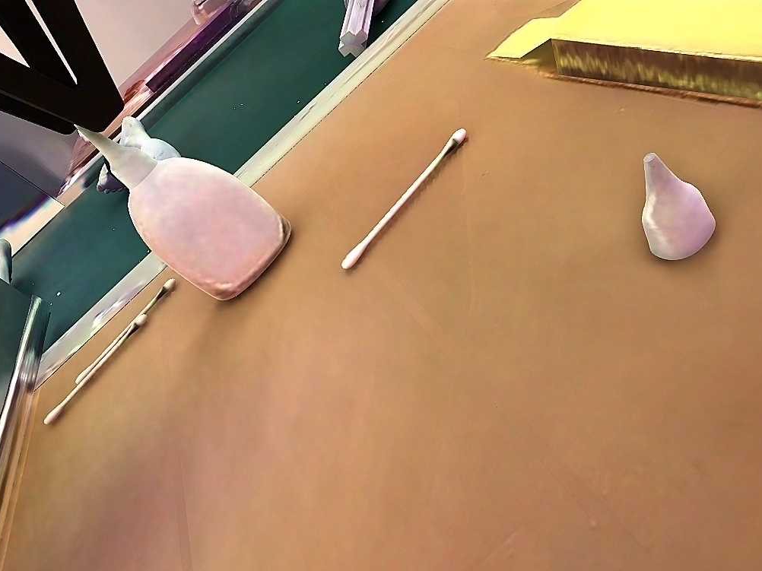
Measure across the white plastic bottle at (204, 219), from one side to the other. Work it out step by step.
Real size ≈ 4.7 cm
Opposite edges: (168, 266), (238, 178)
Apparent size = √((238 - 168)² + (266 - 178)²) = 112 px
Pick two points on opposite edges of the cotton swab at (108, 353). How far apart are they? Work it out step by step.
Real size ≈ 7.2 cm
Opposite edges: (45, 423), (146, 314)
Apparent size = √((146 - 45)² + (423 - 314)²) = 149 px
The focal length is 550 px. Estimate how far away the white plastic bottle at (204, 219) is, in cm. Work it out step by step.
Distance from the camera = focal length × real size / apparent size = 550 × 4.7 / 112 = 23.1 cm
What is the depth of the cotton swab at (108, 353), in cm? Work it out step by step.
Distance from the camera = focal length × real size / apparent size = 550 × 7.2 / 149 = 26.6 cm
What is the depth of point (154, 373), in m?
0.247
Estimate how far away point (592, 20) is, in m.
0.189
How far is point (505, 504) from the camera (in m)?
0.117
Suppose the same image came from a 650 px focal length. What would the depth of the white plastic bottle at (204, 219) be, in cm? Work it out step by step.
Distance from the camera = focal length × real size / apparent size = 650 × 4.7 / 112 = 27.3 cm
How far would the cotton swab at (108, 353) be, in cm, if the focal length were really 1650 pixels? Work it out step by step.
Distance from the camera = focal length × real size / apparent size = 1650 × 7.2 / 149 = 79.7 cm
